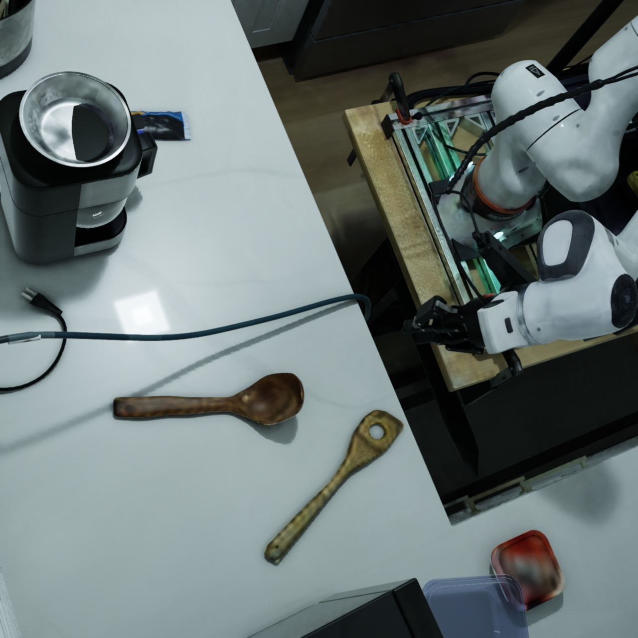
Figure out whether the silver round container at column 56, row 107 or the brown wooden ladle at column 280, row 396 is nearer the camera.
The silver round container
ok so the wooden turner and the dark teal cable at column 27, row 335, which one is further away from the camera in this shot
The wooden turner
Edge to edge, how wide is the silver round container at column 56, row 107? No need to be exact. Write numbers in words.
Thirteen centimetres
